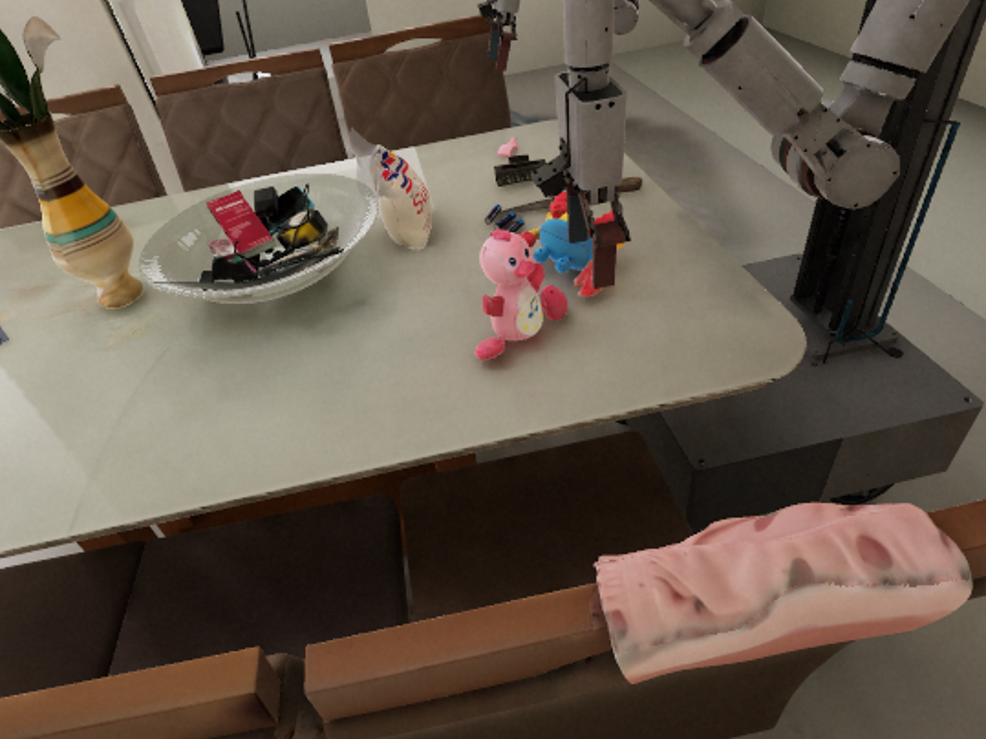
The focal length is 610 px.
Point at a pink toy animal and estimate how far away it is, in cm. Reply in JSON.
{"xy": [516, 297], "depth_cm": 76.1}
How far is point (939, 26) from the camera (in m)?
0.525
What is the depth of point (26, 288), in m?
1.124
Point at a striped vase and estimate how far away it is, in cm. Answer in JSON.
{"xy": [99, 247], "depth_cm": 94.2}
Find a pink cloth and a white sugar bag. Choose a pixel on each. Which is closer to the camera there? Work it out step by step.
Pink cloth: pixel (741, 602), depth ~ 32.7 cm
White sugar bag: pixel (399, 180), depth ~ 99.0 cm
Depths: 32.7 < 99.0
Closer: pink cloth
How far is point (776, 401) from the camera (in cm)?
120.1
